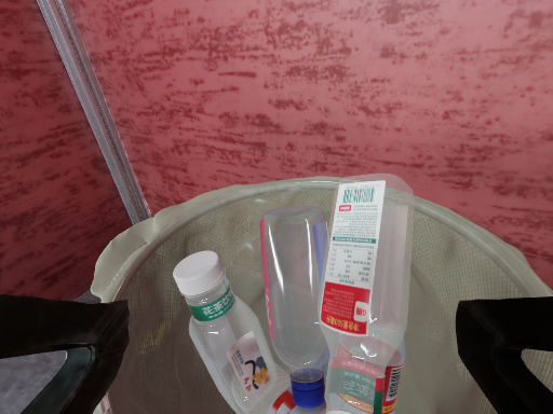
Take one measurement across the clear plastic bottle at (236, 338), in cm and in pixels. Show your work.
Physical span ≈ 6.1 cm
Edge pixels: (202, 357), (261, 326)
Span in the image = √((261 − 202)² + (357 − 326)²) = 67 px
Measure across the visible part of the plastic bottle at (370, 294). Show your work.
Physical span ≈ 7.0 cm
Edge pixels: (319, 291), (409, 297)
Span in the image = √((409 − 319)² + (297 − 291)²) = 90 px
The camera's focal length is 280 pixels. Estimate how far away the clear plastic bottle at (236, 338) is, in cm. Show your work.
Distance = focal length × physical span ÷ span in the image = 280 × 6.1 ÷ 67 = 25.5 cm
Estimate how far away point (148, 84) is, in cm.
48.3
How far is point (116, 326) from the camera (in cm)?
7.2
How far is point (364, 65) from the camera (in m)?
0.303
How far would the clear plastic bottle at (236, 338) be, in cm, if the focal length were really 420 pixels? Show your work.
Distance = focal length × physical span ÷ span in the image = 420 × 6.1 ÷ 67 = 38.2 cm
